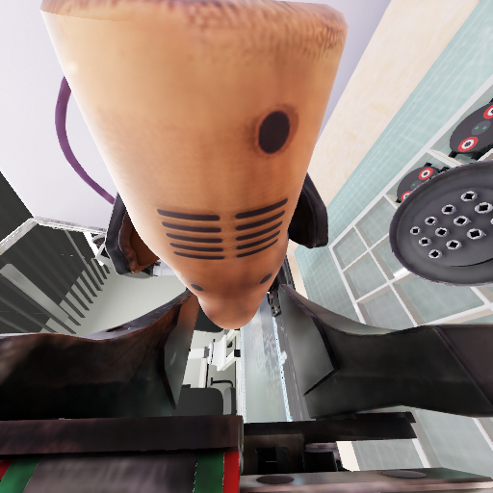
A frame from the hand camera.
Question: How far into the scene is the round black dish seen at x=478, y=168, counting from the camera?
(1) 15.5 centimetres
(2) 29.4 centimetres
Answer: (1) 15.5 centimetres

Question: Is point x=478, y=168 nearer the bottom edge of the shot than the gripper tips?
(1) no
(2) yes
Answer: (1) no

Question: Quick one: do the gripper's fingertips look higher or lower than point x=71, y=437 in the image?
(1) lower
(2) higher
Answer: (2) higher

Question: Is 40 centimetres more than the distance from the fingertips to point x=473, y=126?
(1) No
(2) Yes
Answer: (2) Yes

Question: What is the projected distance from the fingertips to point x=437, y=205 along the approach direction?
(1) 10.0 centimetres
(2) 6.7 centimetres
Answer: (2) 6.7 centimetres

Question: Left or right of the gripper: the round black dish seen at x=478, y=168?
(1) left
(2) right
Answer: (2) right

